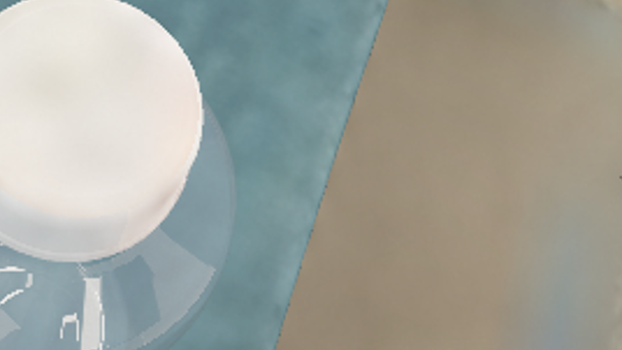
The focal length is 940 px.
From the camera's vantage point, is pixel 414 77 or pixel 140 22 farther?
pixel 414 77

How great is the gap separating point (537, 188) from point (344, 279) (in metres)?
0.314

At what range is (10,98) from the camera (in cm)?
10.6

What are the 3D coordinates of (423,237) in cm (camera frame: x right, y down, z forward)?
(13.9, 7.7, 121.6)

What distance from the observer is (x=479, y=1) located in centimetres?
136.5

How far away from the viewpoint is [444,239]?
1225 millimetres

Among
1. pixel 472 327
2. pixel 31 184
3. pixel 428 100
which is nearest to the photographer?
pixel 31 184

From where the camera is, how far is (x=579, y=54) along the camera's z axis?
139.7cm

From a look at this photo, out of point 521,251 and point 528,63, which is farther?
point 528,63

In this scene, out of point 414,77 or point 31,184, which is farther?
point 414,77

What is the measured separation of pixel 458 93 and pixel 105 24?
1.214 m

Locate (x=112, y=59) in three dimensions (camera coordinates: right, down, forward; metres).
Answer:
(-0.024, -0.014, 0.112)

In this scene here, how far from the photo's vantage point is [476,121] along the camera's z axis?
129.9 centimetres

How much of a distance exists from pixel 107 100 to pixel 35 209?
16mm

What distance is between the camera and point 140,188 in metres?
0.108

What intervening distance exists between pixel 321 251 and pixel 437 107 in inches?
10.68

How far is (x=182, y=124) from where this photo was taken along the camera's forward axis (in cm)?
11.2

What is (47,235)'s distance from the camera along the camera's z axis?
10.9cm

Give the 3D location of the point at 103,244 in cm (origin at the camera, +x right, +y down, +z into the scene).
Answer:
(-2.6, 0.9, 11.5)

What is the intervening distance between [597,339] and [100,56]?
4.037 feet

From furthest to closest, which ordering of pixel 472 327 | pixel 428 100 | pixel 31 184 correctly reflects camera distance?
1. pixel 428 100
2. pixel 472 327
3. pixel 31 184

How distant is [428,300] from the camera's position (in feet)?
3.909
